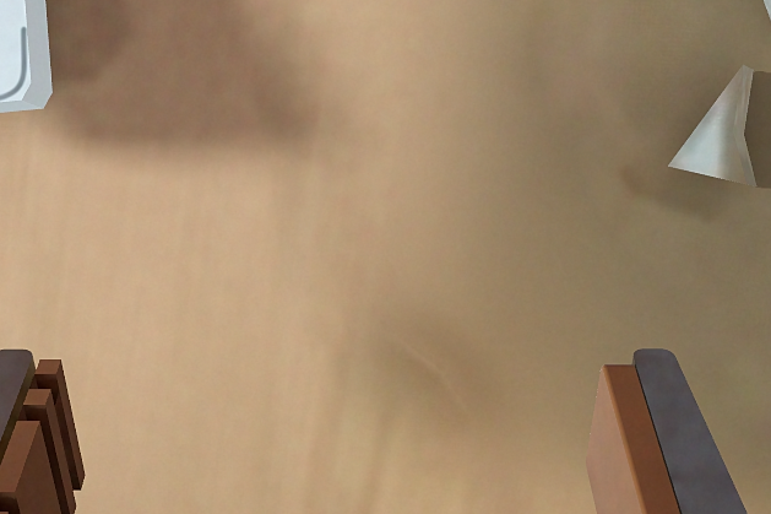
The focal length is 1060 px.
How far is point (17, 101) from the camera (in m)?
0.196
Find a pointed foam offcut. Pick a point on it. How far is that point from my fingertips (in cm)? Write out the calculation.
Where the fingertips would meet: at (334, 413), depth ≈ 10.6 cm
Pointed foam offcut: at (716, 147), depth ≈ 21.1 cm
Ahead = object depth - fingertip depth = 21.1 - 10.6 = 10.5 cm
Right of the fingertips ≈ 7.3 cm
Down from the fingertips ≈ -3.0 cm
Straight-line distance = √(ahead² + right² + down²) = √(10.5² + 7.3² + (-3.0)²) = 13.1 cm
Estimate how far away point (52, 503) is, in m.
0.098
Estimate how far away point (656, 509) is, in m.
0.087
